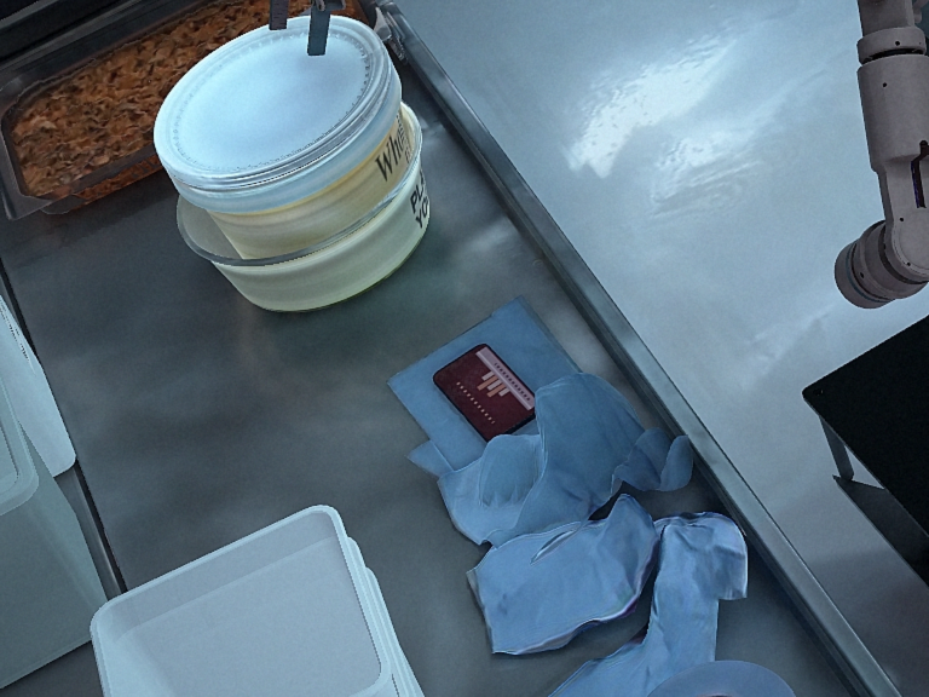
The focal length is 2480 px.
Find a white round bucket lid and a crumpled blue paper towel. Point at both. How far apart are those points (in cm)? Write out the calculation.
White round bucket lid: at (209, 128), depth ≈ 282.7 cm
Crumpled blue paper towel: at (559, 608), depth ≈ 240.3 cm
Gap in the image plane ≈ 63.0 cm
Depth gap = 282.7 - 240.3 = 42.4 cm
Straight-line distance = √(gap in the image plane² + depth gap²) = √(63.0² + 42.4²) = 75.9 cm
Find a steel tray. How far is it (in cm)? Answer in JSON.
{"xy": [55, 38], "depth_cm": 339.5}
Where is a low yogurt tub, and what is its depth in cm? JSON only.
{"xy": [296, 288], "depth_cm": 283.6}
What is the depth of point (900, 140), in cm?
218.0
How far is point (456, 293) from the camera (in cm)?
280.6
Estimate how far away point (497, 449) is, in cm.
253.6
